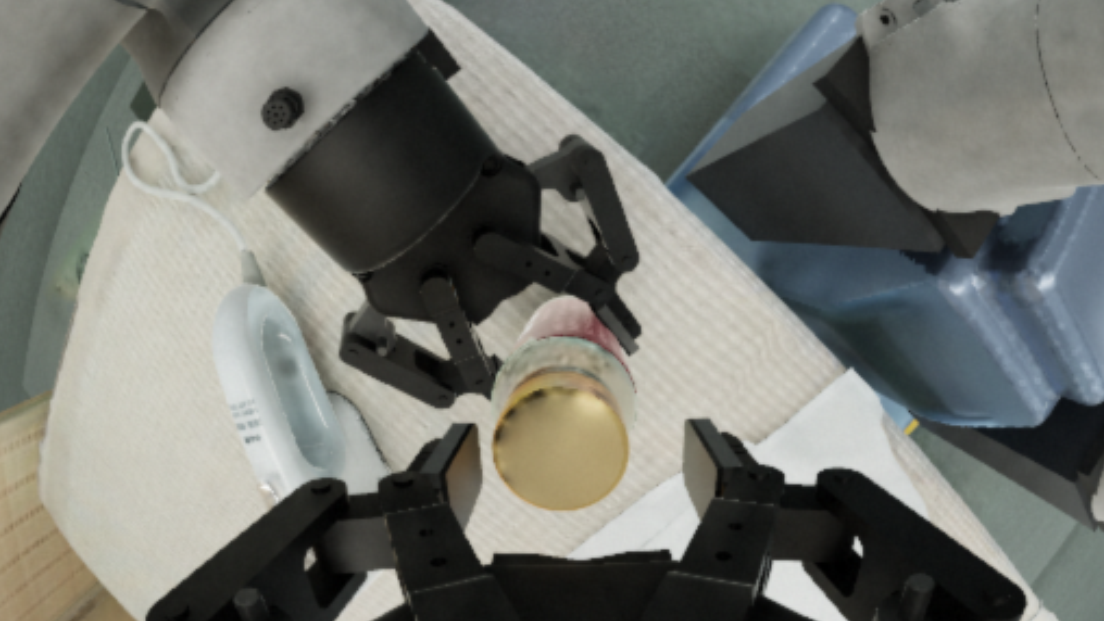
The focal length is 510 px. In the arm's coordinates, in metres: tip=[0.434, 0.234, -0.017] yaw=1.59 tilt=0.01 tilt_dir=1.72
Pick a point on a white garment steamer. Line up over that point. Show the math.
White garment steamer: pixel (253, 372)
Where the gripper would land: (581, 439)
Error right in the picture ≈ -0.173 m
Error up in the picture ≈ 0.000 m
Picture right, in the arm's axes = (cos(yaw), sin(yaw)) = (cos(1.59), sin(1.59)) = (-0.019, 1.000)
Picture up, in the arm's axes = (-sin(yaw), cos(yaw)) = (-1.000, -0.019)
Move = error right × picture right + error up × picture up = -0.173 × (-0.019, 1.000) + 0.000 × (-1.000, -0.019) = (0.003, -0.173) m
Target = tip + move = (0.434, 0.234) + (0.003, -0.173) = (0.437, 0.061) m
Length of the move = √(0.003² + (-0.173)²) = 0.173 m
Lined up to begin with (within 0.02 m)? 0.173 ≥ 0.02, so no
